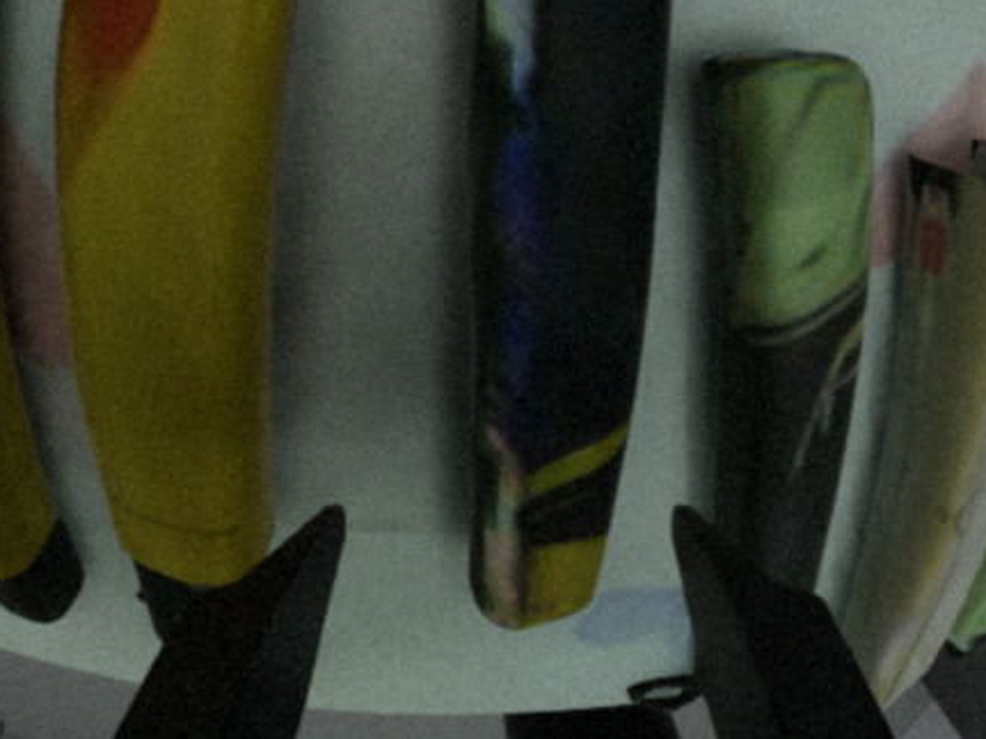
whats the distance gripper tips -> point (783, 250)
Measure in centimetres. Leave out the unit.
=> 8.1
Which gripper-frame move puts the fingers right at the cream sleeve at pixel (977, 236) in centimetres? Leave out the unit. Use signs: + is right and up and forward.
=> (+12.8, +4.2, +5.1)
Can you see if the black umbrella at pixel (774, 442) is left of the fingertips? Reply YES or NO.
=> NO
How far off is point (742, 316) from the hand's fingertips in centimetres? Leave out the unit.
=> 7.9
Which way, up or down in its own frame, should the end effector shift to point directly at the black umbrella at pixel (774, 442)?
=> down
